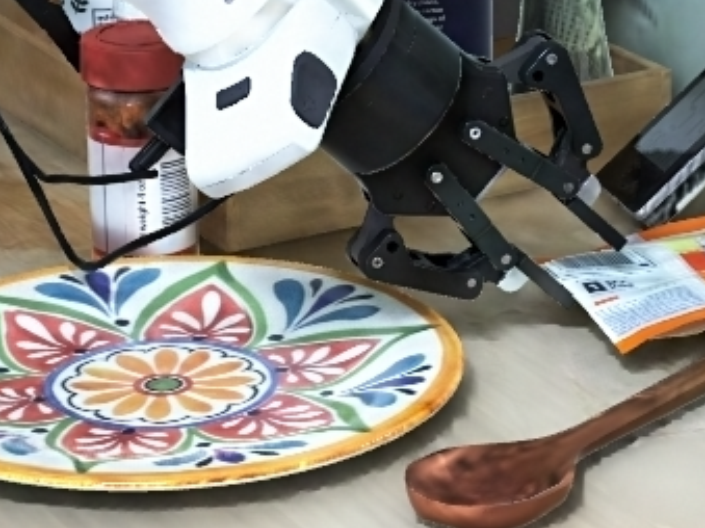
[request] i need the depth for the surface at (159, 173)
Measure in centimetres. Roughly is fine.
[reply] 165
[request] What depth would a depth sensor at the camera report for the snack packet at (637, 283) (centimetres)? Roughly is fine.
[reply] 158
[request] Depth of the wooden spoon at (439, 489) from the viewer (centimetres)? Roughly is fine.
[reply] 141
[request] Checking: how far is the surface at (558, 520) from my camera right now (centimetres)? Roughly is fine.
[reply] 140
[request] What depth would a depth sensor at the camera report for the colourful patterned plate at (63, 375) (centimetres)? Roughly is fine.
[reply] 154
